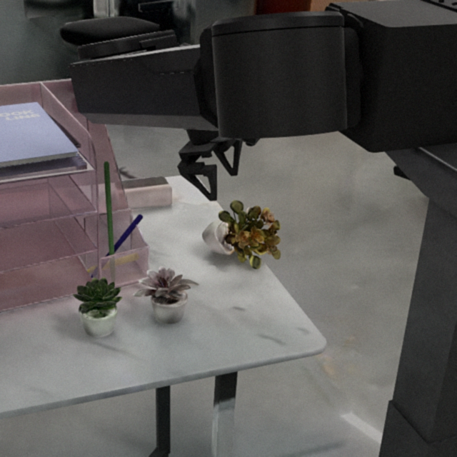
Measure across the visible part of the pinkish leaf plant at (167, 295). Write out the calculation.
True span ≈ 8.8 cm
Opposite edges: (140, 279), (186, 307)
Span in the image = √((186 - 140)² + (307 - 279)²) = 54 px
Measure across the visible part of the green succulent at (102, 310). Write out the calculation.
True span ≈ 9.3 cm
Opposite edges: (92, 278), (110, 333)
Span in the image = √((110 - 92)² + (333 - 278)²) = 58 px
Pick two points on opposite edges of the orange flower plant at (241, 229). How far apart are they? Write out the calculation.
True span ≈ 12.3 cm
Opposite edges: (216, 219), (276, 244)
Span in the image = √((276 - 216)² + (244 - 219)²) = 65 px
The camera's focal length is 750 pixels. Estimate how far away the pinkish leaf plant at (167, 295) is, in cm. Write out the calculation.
Distance = focal length · true span / span in the image = 750 · 8.8 / 54 = 122.2 cm
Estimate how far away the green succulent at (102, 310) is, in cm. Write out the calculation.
Distance = focal length · true span / span in the image = 750 · 9.3 / 58 = 120.3 cm
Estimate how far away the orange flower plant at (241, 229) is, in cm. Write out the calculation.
Distance = focal length · true span / span in the image = 750 · 12.3 / 65 = 141.9 cm
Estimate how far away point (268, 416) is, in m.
2.124
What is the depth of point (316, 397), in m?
2.206
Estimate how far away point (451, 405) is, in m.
0.772
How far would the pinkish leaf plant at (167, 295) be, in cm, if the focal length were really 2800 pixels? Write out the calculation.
Distance = focal length · true span / span in the image = 2800 · 8.8 / 54 = 456.3 cm
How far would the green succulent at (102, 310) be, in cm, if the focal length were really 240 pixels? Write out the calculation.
Distance = focal length · true span / span in the image = 240 · 9.3 / 58 = 38.5 cm
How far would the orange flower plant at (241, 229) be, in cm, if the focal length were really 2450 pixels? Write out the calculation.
Distance = focal length · true span / span in the image = 2450 · 12.3 / 65 = 463.6 cm
